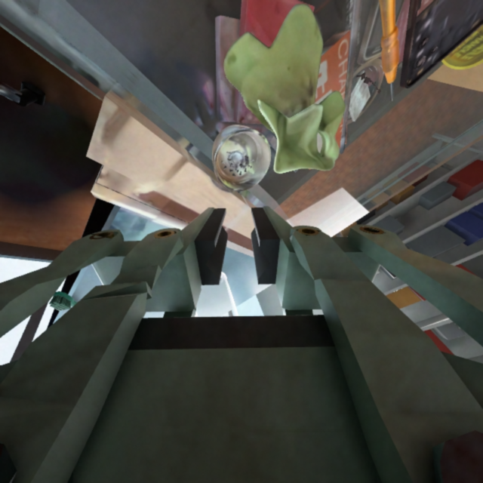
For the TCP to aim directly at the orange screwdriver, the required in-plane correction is 0.10 metres to the right and 0.12 metres up.
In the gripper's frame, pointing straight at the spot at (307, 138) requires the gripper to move up.
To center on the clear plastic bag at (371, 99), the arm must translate right.
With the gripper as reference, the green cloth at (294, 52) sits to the right.
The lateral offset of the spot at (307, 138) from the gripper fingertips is 0.06 metres to the right.
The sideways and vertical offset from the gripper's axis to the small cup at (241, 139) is 0.00 metres to the right and 0.06 metres up.
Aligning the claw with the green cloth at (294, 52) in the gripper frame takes 0.04 metres to the right and 0.10 metres up.
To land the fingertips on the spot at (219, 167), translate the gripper 0.02 metres to the left, 0.03 metres up and 0.06 metres forward.
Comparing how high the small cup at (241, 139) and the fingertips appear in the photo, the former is higher.
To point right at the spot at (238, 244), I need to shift 0.00 metres to the left and 0.07 metres down.
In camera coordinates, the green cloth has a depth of 0.10 metres.
